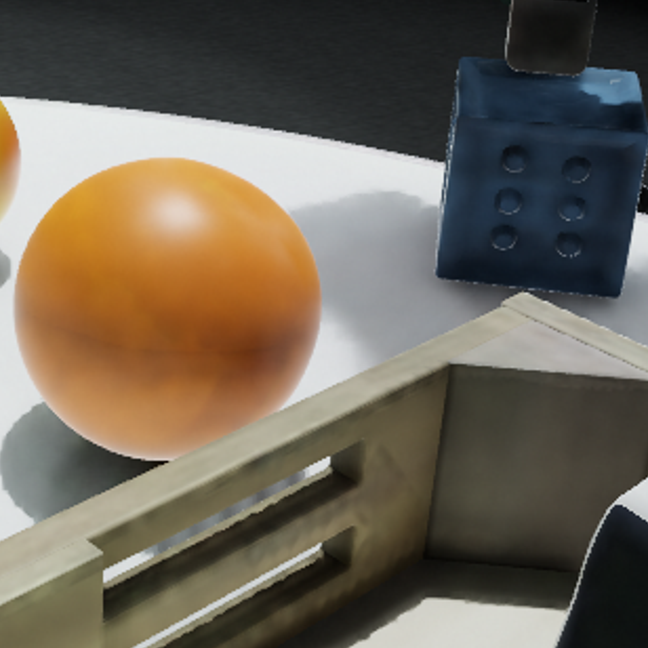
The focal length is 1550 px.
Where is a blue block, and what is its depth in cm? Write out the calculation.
Pixel: (543, 186)
Endpoints: (446, 165), (640, 187)
Apparent size = √((640 - 446)² + (187 - 165)²) = 195 px
Real size ≈ 5.6 cm
Distance from the camera = focal length × real size / apparent size = 1550 × 5.6 / 195 = 44.5 cm
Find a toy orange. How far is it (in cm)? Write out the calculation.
Pixel: (177, 272)
Endpoints: (25, 367), (304, 237)
Apparent size = √((304 - 25)² + (367 - 237)²) = 308 px
Real size ≈ 6.9 cm
Distance from the camera = focal length × real size / apparent size = 1550 × 6.9 / 308 = 34.7 cm
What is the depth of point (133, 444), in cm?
34.6
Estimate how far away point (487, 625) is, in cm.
31.7
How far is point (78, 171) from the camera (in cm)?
52.8
